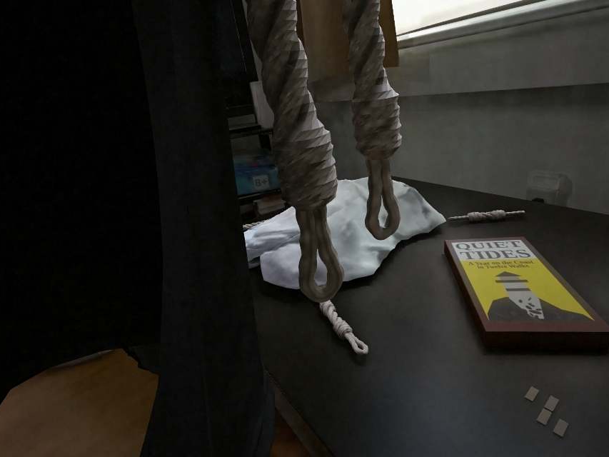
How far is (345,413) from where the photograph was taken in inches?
10.55

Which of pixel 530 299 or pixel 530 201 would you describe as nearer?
pixel 530 299

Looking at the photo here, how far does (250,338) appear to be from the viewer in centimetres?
9.3

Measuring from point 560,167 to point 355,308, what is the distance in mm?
825

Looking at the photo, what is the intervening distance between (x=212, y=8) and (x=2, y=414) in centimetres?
149.3

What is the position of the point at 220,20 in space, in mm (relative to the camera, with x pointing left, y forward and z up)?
(336, 1367, 842)

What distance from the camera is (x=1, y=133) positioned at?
0.246 ft

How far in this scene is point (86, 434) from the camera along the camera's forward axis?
83.4cm

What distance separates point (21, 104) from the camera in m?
0.072

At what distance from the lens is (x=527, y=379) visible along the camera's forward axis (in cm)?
26.5

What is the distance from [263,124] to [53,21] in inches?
54.95

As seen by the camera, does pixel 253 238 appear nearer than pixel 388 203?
No

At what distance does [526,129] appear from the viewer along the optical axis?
88.8 centimetres

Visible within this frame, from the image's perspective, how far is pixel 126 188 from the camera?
0.084 m

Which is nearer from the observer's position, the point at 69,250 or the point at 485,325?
the point at 69,250

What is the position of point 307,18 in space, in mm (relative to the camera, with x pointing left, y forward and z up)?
(-13, 1099, 693)

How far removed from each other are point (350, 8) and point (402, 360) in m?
0.295
